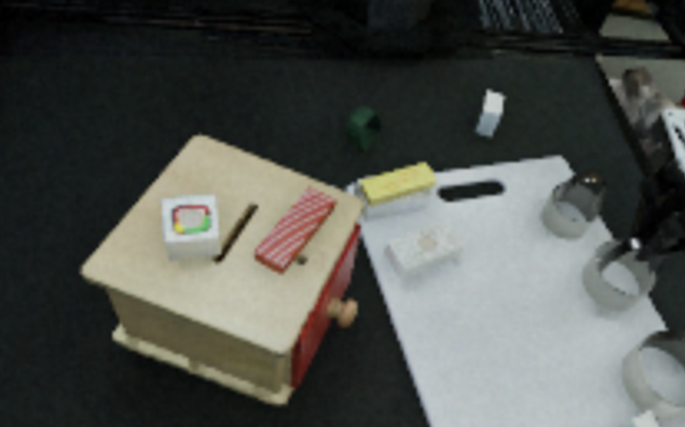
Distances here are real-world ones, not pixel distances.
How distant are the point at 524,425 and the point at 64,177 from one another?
48.2 cm

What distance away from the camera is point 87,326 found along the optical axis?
1.703 feet

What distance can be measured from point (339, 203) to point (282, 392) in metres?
0.159

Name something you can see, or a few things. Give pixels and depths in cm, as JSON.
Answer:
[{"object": "wooden box", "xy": [183, 306], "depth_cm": 41.5}]

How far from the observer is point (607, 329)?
0.549 m

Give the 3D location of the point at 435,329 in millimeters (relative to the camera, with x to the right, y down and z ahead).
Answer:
(90, 109, 534)

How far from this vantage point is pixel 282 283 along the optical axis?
1.418ft

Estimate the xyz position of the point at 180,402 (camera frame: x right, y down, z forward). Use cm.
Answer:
(-12.2, 15.2, 48.5)

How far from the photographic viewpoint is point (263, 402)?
489 mm

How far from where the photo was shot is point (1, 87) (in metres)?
0.673

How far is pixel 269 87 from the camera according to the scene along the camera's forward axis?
28.23 inches

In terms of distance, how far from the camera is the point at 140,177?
61.9 centimetres

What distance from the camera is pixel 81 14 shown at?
74.7cm

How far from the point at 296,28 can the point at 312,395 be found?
475 mm

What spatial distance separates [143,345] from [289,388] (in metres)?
0.121
